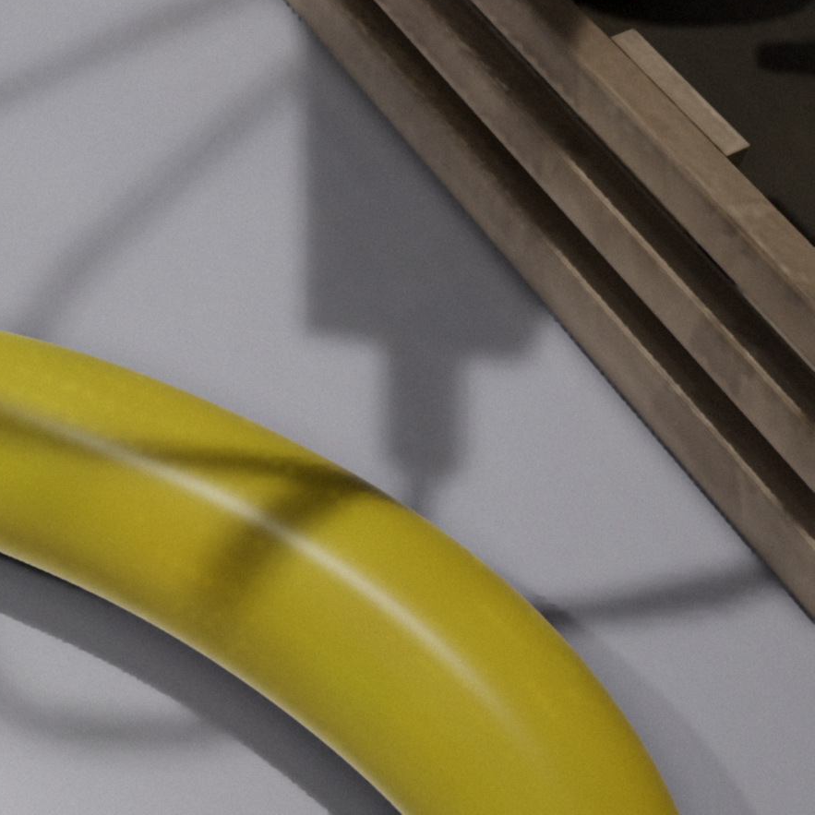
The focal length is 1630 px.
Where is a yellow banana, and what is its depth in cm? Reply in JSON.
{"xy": [407, 641], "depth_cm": 22.6}
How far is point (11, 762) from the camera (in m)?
0.249
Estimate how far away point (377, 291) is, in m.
0.309
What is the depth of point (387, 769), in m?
0.228
